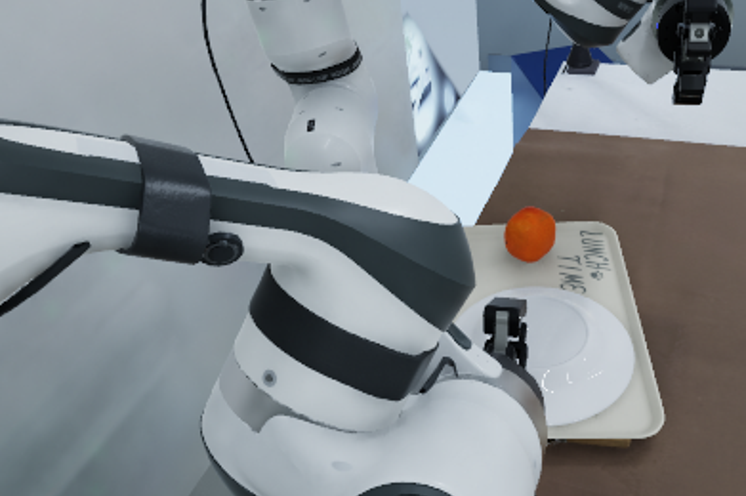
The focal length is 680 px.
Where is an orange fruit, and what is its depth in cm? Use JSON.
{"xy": [529, 229], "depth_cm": 91.1}
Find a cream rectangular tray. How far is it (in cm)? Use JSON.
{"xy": [596, 254], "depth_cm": 95.6}
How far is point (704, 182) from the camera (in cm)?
110.6
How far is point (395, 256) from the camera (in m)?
0.30
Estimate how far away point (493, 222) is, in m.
1.08
